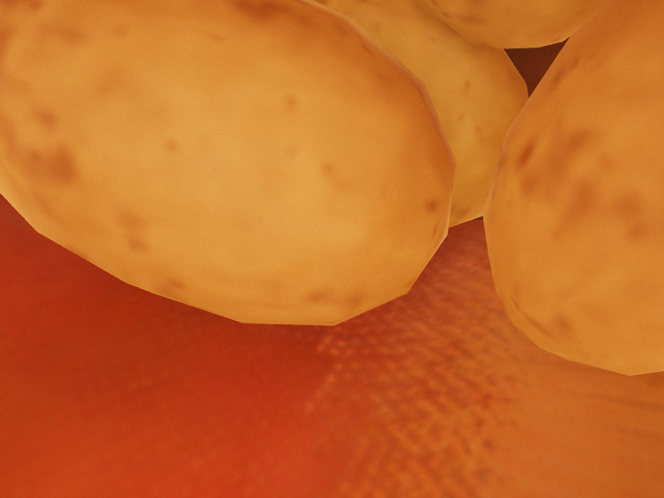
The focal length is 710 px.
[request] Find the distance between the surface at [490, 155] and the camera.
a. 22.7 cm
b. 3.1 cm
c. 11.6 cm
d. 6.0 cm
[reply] c
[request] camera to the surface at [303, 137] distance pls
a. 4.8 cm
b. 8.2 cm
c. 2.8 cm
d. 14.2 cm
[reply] b
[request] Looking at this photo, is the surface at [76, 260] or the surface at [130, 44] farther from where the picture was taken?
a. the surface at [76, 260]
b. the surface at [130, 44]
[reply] a
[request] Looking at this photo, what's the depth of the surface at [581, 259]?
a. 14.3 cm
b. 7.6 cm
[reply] b
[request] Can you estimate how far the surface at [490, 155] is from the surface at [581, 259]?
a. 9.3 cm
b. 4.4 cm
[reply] b
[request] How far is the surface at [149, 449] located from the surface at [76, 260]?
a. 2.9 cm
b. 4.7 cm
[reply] b
